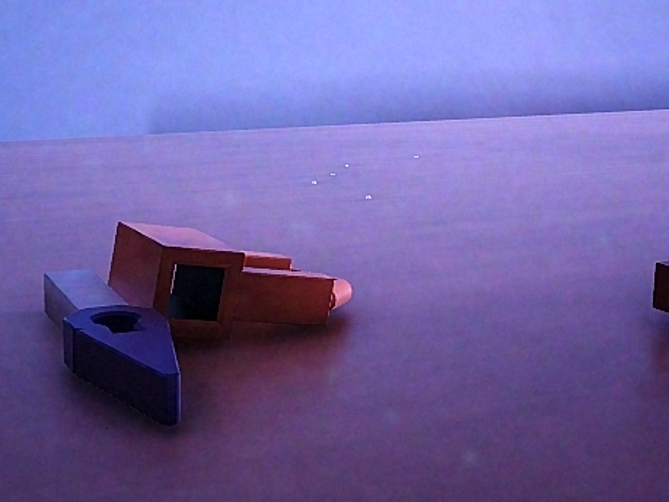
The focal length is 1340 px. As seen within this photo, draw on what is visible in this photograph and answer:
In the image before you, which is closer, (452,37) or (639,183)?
(639,183)

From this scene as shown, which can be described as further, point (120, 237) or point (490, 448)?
point (120, 237)

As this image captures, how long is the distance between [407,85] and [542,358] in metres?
1.90

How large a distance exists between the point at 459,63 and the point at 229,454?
199.0 cm

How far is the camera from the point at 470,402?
187 mm

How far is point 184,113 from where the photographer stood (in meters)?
1.91

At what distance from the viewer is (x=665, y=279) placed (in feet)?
0.73

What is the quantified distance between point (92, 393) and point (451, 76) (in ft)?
6.44

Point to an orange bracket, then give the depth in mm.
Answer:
[247,279], 210 mm

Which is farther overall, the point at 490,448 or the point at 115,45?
the point at 115,45

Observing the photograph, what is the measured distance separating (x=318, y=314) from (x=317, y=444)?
5.0 cm

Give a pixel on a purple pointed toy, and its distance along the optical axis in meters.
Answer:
[127,353], 0.180 meters

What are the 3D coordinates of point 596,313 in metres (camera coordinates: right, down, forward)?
(0.046, 0.011, 0.233)

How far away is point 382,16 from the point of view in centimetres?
203.2

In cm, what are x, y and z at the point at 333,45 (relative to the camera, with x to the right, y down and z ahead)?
(-0.2, -30.8, 200.1)

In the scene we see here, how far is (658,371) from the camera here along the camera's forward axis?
7.95 inches

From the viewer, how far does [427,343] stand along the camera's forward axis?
0.21m

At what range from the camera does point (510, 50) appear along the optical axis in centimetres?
216.1

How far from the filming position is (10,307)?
22.8 cm
